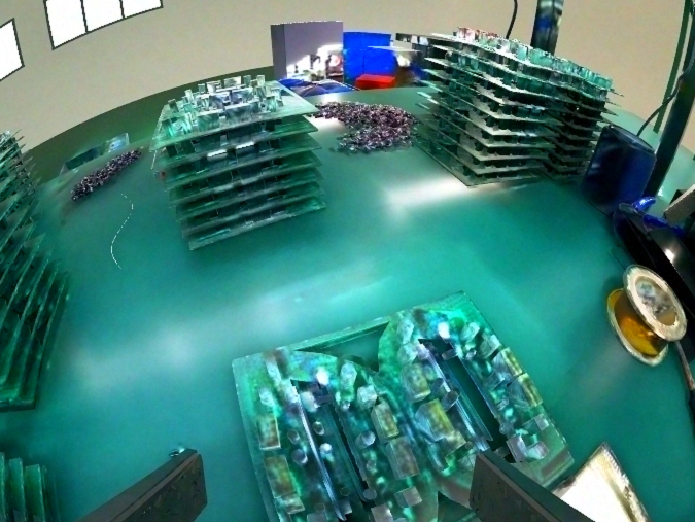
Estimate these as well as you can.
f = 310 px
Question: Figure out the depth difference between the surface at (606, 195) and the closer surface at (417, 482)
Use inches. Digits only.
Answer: 8.6

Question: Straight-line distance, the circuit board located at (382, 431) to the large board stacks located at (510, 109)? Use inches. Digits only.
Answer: 14.9

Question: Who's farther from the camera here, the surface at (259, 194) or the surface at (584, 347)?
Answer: surface at (259, 194)

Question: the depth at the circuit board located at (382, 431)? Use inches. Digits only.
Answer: 5.5

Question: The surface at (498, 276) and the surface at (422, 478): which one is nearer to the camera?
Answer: surface at (422, 478)

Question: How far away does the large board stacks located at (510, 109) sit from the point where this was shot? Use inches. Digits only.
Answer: 12.6

